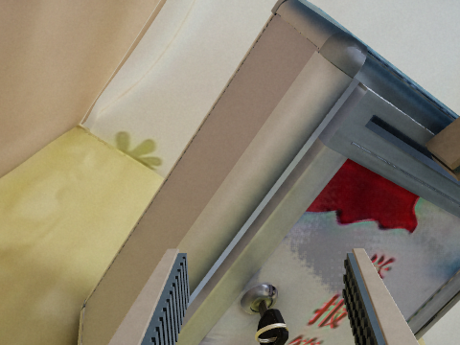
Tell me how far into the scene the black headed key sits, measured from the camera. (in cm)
around 22.6 cm
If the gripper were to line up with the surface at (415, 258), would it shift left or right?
right
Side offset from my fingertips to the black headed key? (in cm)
right: 0.2 cm
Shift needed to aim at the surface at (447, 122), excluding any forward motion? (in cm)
right: 9.4 cm / up: 3.8 cm
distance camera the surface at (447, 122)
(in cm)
around 22.9 cm
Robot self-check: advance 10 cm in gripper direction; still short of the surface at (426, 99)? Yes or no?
no
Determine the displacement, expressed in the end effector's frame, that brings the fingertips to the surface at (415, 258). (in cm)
right: 9.2 cm / down: 5.2 cm / forward: 10.0 cm
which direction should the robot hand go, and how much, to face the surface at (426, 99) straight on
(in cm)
right: 8.1 cm / up: 5.0 cm
